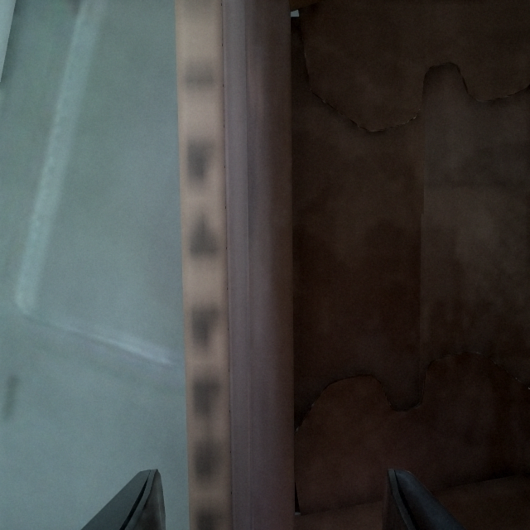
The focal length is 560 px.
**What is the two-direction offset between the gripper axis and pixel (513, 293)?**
9.4 cm right / 2.2 cm down

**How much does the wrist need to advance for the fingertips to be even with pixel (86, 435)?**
12.5 cm

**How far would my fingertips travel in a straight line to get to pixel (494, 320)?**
15.6 cm

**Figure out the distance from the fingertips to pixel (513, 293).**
16.0 cm

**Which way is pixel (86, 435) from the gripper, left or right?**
left

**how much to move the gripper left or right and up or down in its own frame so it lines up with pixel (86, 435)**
8.0 cm left / 9.0 cm down

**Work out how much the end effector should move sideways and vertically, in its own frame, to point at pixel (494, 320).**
8.8 cm right / 3.2 cm down

